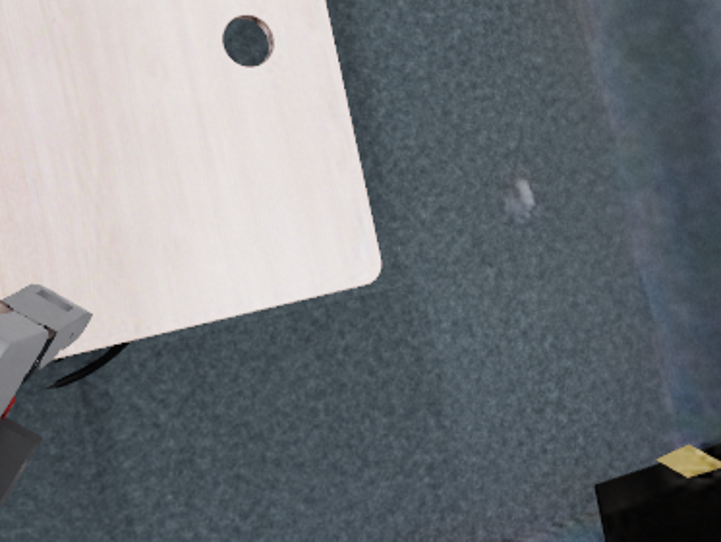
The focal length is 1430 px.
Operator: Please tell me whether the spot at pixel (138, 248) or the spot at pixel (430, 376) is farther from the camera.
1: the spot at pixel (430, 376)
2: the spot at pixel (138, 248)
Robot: 1: the spot at pixel (430, 376)
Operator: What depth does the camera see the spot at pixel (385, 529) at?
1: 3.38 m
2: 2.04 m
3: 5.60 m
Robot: 2: 2.04 m
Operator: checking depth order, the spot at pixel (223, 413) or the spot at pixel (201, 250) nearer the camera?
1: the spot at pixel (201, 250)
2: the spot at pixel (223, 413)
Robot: 1: the spot at pixel (201, 250)
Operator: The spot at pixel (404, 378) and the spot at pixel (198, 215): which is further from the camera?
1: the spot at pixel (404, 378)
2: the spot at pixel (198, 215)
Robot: 1: the spot at pixel (404, 378)
